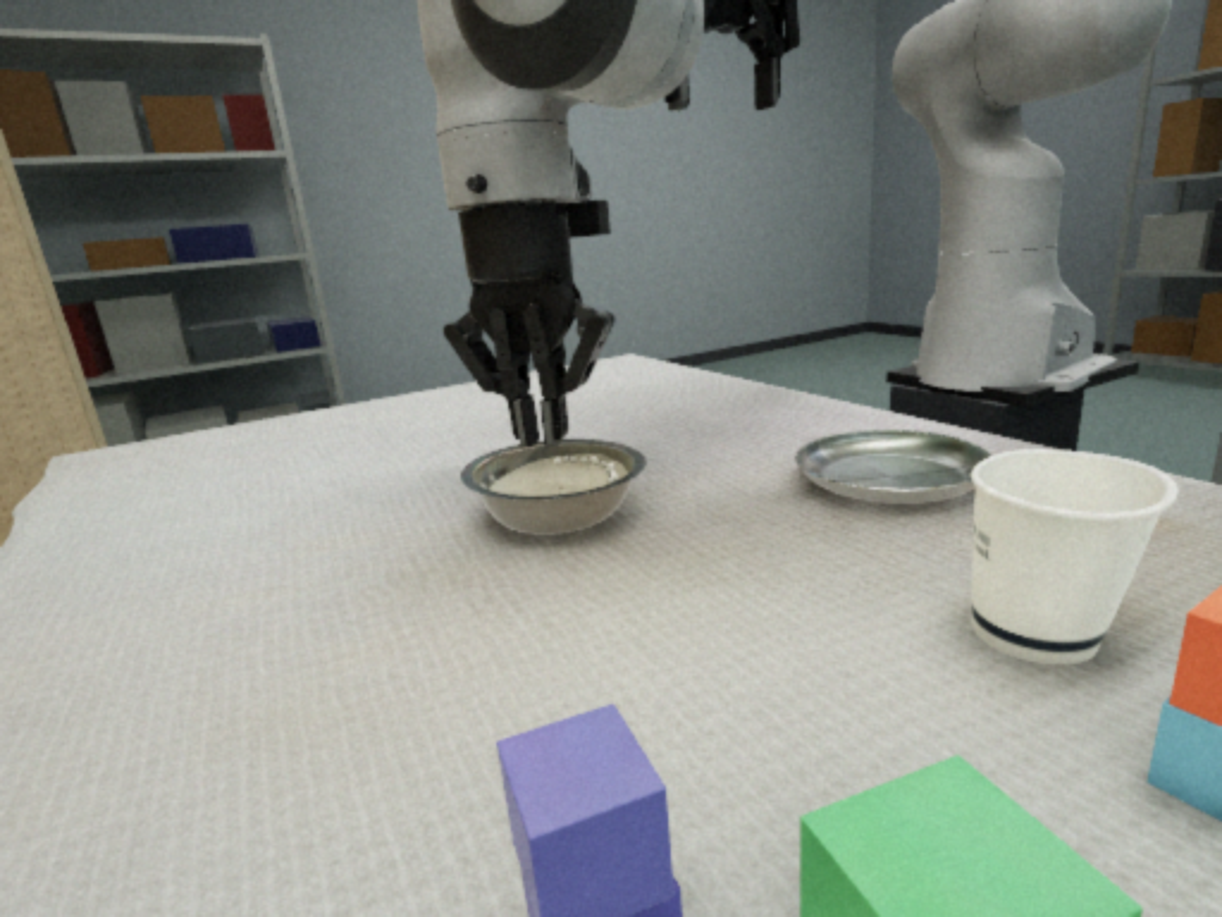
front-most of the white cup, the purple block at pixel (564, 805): the purple block
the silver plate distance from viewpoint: 55.4 cm
